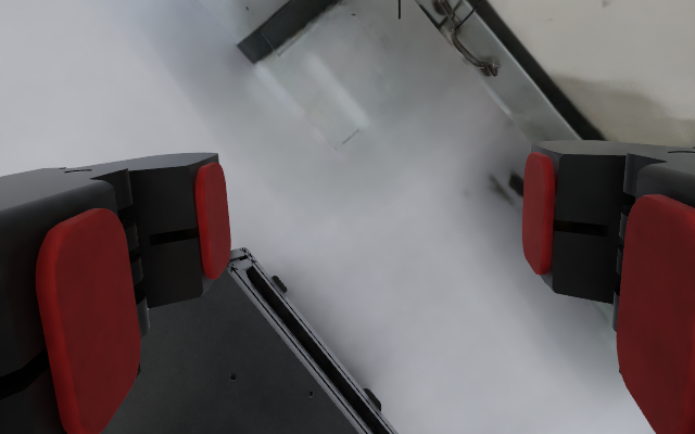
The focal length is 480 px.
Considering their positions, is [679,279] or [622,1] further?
[622,1]

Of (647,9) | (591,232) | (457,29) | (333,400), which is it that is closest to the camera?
(591,232)

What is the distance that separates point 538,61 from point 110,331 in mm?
489

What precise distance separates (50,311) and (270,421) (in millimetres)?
731

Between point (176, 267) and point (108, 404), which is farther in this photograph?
point (176, 267)

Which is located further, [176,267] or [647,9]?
[647,9]

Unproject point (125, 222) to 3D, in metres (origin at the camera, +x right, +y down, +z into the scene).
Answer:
(-0.054, 0.001, 0.118)

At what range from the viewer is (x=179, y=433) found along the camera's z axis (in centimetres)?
73.7

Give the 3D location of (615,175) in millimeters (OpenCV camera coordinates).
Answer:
(65, -10, 117)

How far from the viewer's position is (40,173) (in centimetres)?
11.1

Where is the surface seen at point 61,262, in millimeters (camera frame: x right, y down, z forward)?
(-40, 6, 67)

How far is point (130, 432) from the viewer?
0.741 m

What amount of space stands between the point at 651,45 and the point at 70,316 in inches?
17.70

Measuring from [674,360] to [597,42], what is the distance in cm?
42.7

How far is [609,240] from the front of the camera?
0.120 meters

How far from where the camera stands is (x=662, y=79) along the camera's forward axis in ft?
1.293

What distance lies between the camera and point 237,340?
0.732 m

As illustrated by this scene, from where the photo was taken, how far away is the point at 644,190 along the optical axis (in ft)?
0.269

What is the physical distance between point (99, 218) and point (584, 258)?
0.112 m

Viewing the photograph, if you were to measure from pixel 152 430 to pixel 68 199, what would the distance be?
0.781m

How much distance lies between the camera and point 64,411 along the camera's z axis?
2.72 inches

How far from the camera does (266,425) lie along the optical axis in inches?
28.72

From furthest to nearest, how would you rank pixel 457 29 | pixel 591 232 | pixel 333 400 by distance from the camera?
pixel 333 400, pixel 457 29, pixel 591 232
